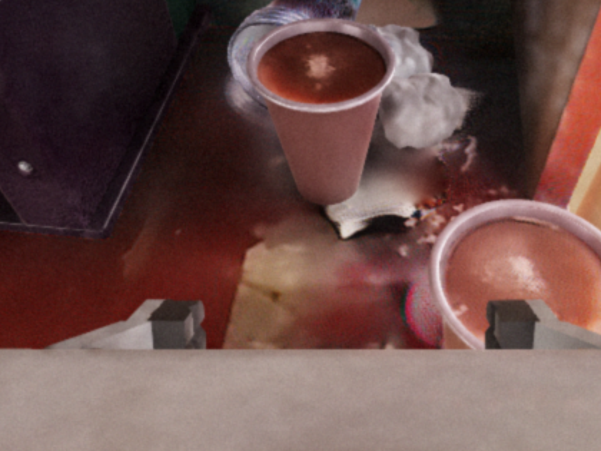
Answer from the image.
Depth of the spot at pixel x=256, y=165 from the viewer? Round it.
Around 19 in
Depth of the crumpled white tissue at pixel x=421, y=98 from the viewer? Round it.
Around 18 in
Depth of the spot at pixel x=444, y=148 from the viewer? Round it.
Around 19 in
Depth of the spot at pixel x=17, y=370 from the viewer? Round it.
Around 4 in
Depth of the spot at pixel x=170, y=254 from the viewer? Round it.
Around 17 in
